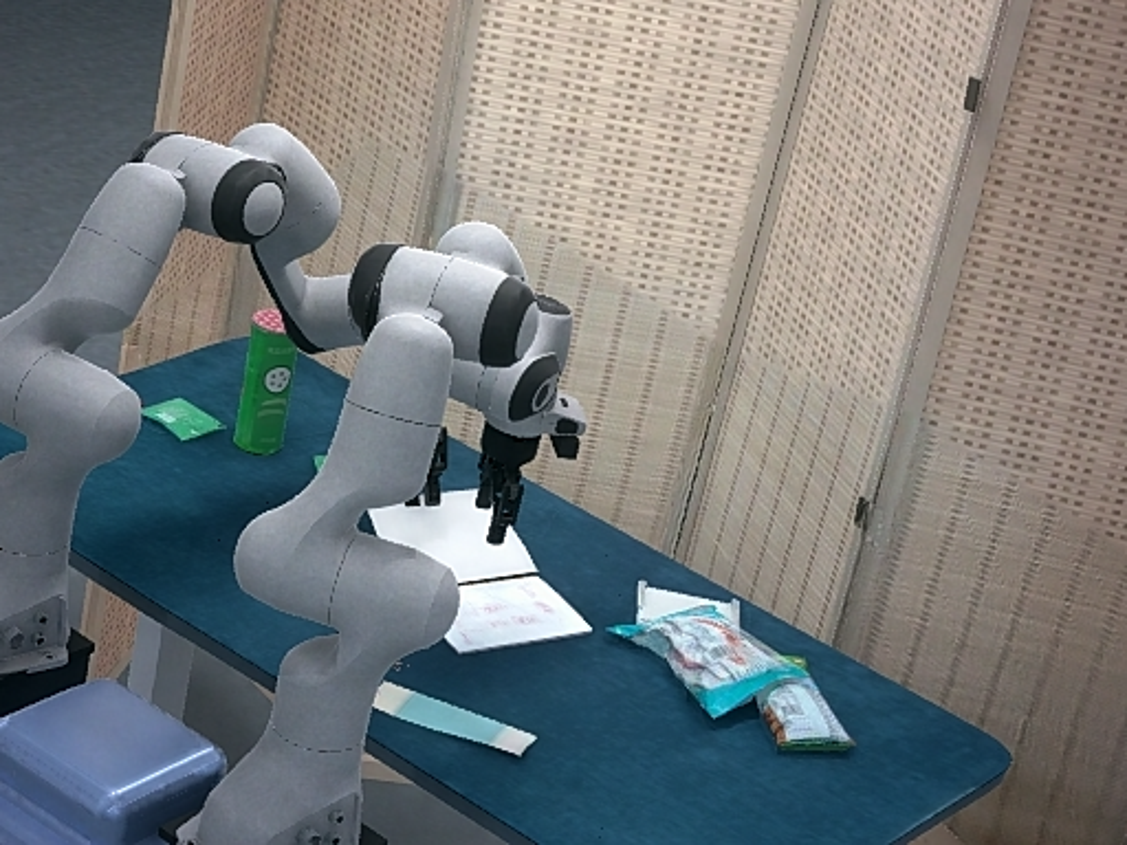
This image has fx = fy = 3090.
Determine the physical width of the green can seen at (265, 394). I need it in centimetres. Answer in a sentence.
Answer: That'd be about 7 centimeters.
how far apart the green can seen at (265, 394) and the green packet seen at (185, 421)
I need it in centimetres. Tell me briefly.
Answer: ~14 centimeters
